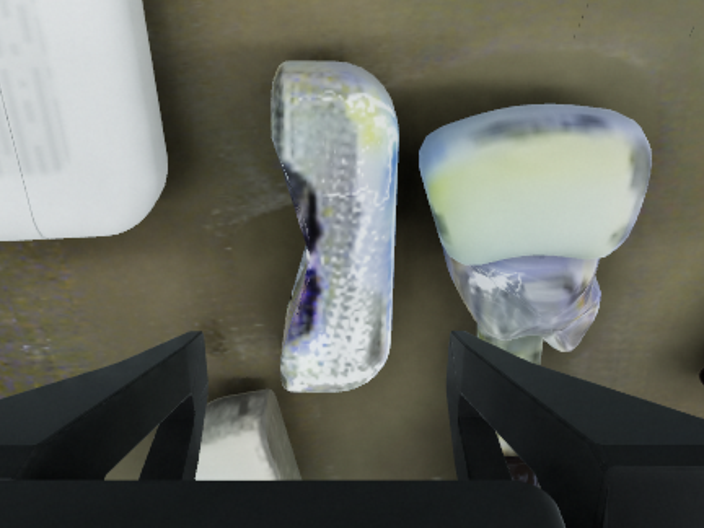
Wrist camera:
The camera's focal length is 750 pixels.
What is the distance between the camera and the black handled mallet at pixel x=499, y=171? Roughly is fine. Say it as you would aloud.

eighteen centimetres

I want the depth gap: how far behind the spot at x=506, y=471 is the spot at x=470, y=277? Roughly is fine. Say it as you would aloud.

seven centimetres

Estimate depth: the spot at x=259, y=450. Roughly is fine. Say it as you would aloud.

twenty-two centimetres

What distance separates the whitish notched block at pixel x=331, y=129 from the camera? Roughly is fine. Say it as you would aloud.

seventeen centimetres

In this picture, how far from the camera is the spot at x=515, y=251? Roughly is fine. Say it as you would aloud.

nineteen centimetres

Which is farther from the spot the photo was taken from, the spot at x=261, y=432 or the spot at x=25, y=173?

the spot at x=261, y=432

Find the distance between the whitish notched block at pixel x=331, y=129 and the black handled mallet at pixel x=499, y=171. Roughly is fine. Say it as you would aloud.

four centimetres

Let me check the distance from the spot at x=261, y=432 to the spot at x=506, y=471. Roughly is fine. Say it as you would aloud.

ten centimetres

